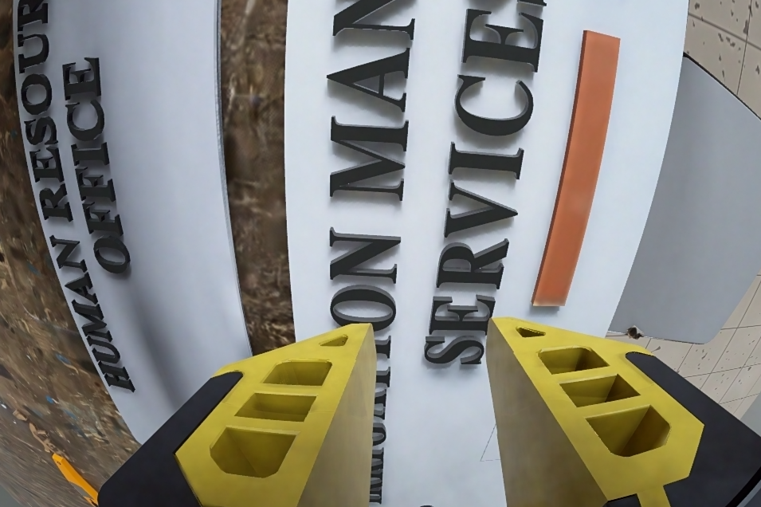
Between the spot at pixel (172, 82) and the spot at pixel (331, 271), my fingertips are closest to the spot at pixel (331, 271).
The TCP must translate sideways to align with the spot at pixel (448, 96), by 6 millimeters right.
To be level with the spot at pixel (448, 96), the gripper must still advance 48 millimeters.
